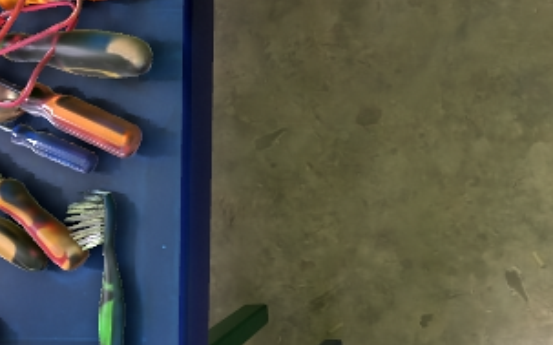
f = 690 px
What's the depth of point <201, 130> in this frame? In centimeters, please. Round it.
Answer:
Close to 51 cm.
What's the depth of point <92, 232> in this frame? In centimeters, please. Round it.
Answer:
Close to 49 cm.
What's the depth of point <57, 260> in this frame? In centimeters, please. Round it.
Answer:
Close to 49 cm.
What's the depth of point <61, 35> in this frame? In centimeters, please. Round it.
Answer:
Close to 48 cm.
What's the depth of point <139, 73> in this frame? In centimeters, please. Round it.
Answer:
Close to 47 cm.
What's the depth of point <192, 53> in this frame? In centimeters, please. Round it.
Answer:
Close to 49 cm.
